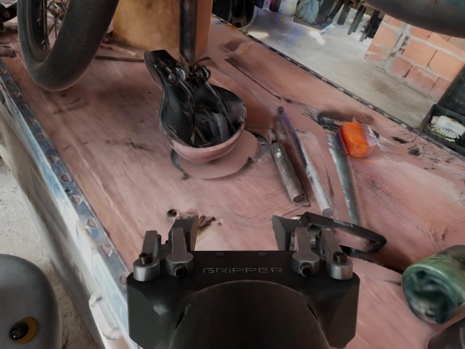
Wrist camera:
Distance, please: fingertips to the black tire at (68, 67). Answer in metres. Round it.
0.31 metres

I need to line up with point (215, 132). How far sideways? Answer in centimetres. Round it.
2 centimetres left

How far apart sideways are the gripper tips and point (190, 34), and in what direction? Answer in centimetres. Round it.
5 centimetres left

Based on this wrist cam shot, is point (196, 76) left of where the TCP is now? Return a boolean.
true

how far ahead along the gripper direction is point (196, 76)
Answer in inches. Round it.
9 inches

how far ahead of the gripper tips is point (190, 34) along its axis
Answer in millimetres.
194 millimetres

